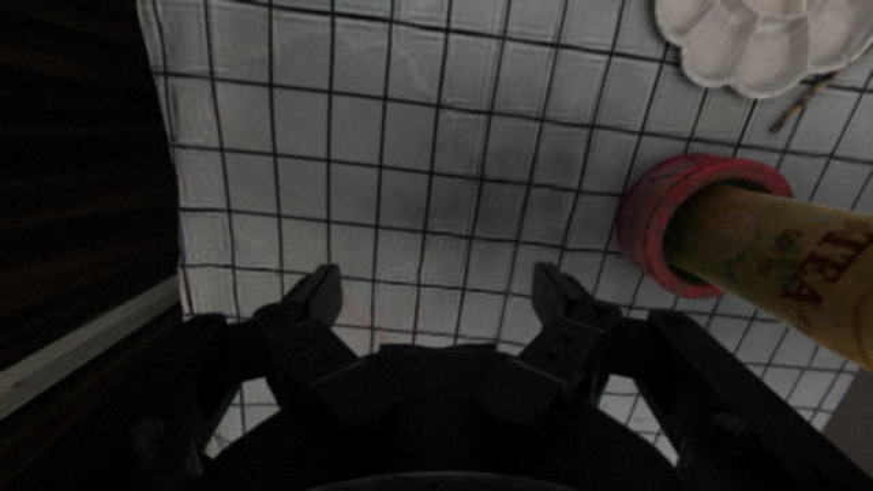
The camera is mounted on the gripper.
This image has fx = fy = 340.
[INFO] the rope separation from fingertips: 316 millimeters
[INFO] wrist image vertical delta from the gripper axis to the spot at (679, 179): up: 33 millimeters
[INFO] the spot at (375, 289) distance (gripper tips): 150 millimeters
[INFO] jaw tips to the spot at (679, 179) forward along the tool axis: 88 millimeters
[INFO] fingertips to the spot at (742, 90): 259 millimeters
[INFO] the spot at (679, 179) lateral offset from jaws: right: 166 millimeters
